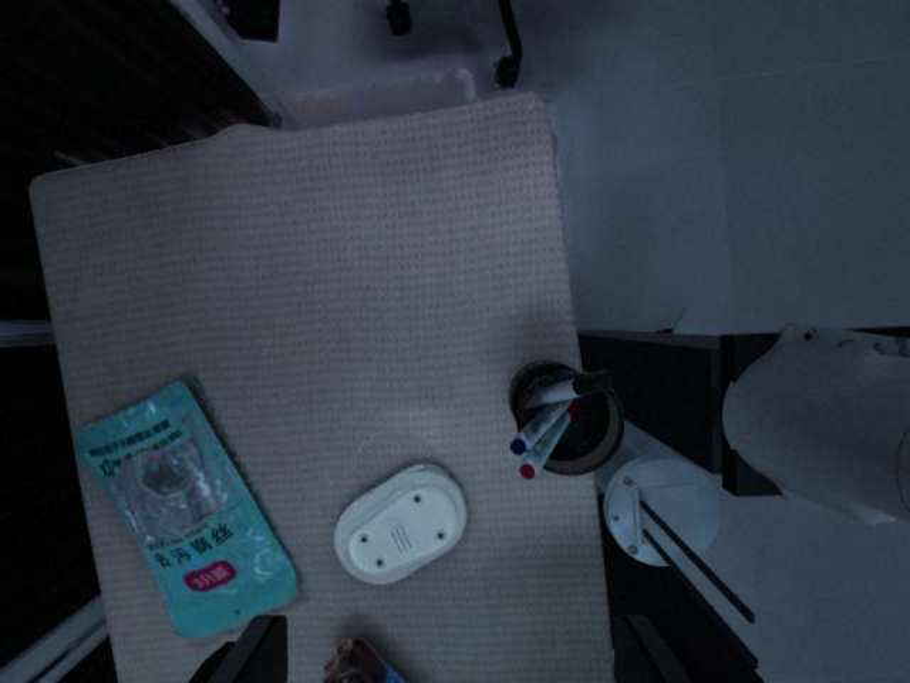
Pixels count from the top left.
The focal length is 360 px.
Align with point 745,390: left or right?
Right.
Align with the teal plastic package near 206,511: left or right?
Left.
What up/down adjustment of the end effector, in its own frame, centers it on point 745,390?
Up: 0.9 inches.
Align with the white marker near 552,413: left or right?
Right.
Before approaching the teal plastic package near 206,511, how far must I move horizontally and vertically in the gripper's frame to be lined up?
Left: 10.7 inches, then down: 4.5 inches.
